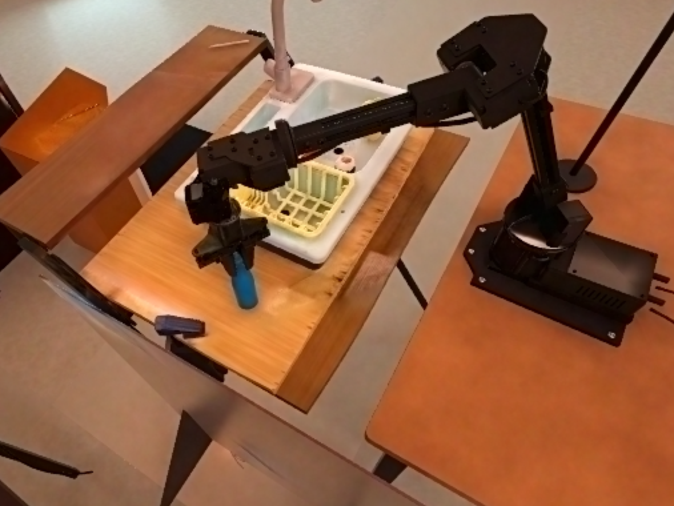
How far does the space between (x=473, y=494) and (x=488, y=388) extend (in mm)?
136

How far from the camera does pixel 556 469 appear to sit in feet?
1.757

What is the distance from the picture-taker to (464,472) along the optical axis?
0.526m

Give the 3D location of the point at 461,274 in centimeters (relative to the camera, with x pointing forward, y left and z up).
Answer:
(69.6, -18.5, -3.6)

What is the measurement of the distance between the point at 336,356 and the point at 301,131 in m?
0.316

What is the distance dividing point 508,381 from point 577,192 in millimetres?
375

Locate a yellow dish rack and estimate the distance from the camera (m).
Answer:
(303, 232), 0.592 m

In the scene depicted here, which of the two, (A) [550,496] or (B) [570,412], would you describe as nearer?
(A) [550,496]

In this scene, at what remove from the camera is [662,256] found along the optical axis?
72.8 centimetres

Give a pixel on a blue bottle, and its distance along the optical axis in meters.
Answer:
[248,282], 0.569 meters

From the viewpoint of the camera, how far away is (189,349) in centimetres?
62.7

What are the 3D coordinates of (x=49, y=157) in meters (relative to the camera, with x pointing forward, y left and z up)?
(0.690, 0.494, 0.165)

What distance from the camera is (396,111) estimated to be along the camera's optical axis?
1.365 ft

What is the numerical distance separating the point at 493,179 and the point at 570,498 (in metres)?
0.508

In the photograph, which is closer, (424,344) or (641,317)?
(424,344)

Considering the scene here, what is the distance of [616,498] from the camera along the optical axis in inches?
20.51

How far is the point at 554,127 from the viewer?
90.3 cm

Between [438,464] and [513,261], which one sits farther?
[513,261]

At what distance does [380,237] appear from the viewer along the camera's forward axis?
0.721 meters
